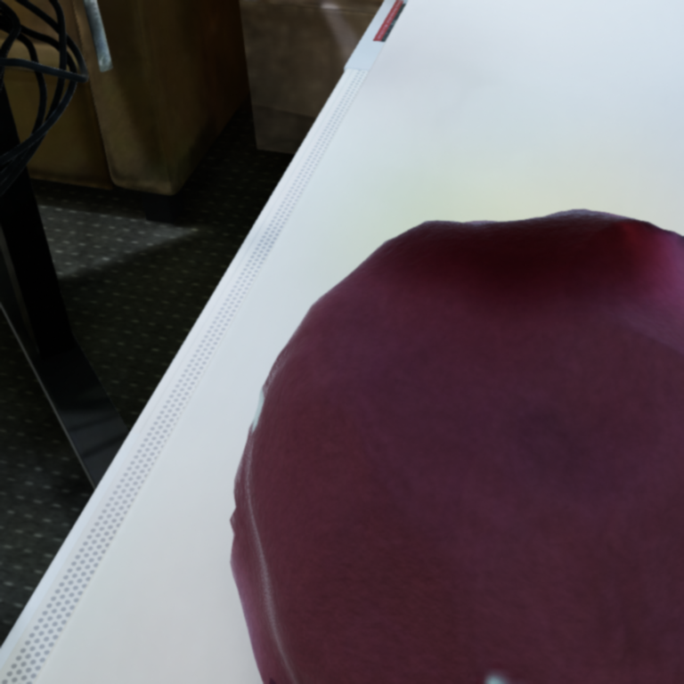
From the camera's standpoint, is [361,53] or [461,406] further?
[361,53]

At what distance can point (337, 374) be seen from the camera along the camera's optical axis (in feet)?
1.084

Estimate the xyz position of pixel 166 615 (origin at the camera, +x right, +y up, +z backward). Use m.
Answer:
(-0.069, -0.108, -0.480)

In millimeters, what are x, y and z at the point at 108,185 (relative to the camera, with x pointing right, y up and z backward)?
(-372, 249, -1930)

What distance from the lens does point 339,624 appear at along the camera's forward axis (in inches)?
12.85

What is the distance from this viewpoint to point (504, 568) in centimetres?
29.7

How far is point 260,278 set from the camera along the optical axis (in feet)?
2.071

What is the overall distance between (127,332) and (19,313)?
15.9 centimetres

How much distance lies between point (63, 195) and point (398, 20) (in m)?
1.324

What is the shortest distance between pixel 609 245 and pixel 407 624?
0.115 meters

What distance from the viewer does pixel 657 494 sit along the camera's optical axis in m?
0.299

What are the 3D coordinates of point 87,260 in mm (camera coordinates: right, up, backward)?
(-400, 128, -1911)

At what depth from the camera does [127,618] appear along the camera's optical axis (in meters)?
0.480

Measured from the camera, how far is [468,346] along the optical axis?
1.060ft

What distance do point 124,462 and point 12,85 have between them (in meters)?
1.239

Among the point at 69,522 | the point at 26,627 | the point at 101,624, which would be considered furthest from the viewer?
the point at 69,522

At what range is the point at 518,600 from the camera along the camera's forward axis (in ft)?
0.977

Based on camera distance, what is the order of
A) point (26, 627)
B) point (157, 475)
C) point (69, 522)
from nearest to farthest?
point (157, 475), point (26, 627), point (69, 522)

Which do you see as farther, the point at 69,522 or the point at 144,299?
the point at 144,299

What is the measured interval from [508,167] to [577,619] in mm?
431

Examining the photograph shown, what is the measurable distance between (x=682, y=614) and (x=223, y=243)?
5.437 ft

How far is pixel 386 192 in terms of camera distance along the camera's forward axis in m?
0.681
